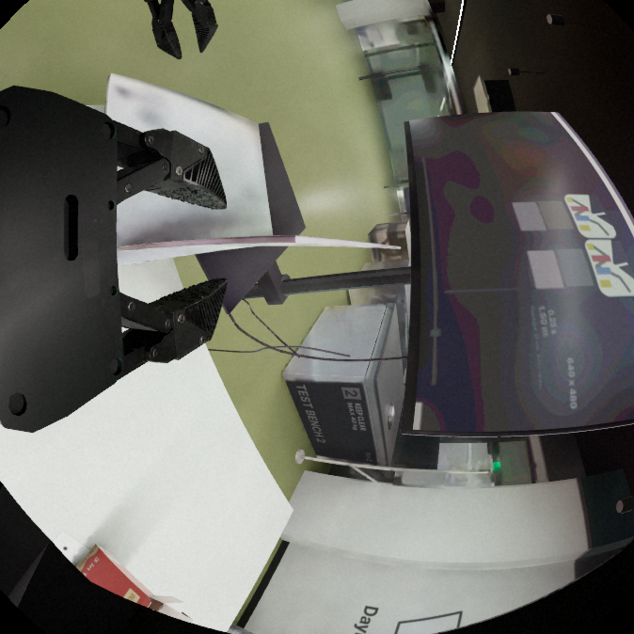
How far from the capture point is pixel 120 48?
776 millimetres

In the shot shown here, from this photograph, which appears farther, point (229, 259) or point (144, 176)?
point (229, 259)

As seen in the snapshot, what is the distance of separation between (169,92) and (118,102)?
10.1 cm

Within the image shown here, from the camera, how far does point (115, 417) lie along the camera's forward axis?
1.192ft

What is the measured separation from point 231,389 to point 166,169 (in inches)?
68.97

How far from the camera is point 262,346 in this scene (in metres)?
2.04

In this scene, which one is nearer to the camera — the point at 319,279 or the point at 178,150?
the point at 178,150

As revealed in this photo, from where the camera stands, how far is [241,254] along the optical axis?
50.3 cm

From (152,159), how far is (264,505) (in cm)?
86.6

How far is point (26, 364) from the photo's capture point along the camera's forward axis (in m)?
0.04

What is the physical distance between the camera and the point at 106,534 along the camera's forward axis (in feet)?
0.95

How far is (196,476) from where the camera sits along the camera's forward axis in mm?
503

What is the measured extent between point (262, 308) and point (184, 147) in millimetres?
1977

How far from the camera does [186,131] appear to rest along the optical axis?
0.35 meters

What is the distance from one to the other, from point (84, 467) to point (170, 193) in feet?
1.40

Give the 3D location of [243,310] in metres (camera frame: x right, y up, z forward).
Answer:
(-0.481, 0.039, 1.853)

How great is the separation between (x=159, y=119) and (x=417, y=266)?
0.42 m

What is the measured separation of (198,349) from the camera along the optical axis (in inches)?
21.66

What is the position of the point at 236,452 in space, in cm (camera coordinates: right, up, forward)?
(-19.2, -32.7, 62.9)

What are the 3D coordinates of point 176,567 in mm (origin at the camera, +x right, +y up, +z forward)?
(-290, -523, 394)

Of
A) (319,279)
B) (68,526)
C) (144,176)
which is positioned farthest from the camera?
(319,279)

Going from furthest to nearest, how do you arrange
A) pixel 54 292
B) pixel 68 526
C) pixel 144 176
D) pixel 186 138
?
pixel 68 526 > pixel 186 138 > pixel 144 176 > pixel 54 292

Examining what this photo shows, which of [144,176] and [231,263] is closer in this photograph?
[144,176]
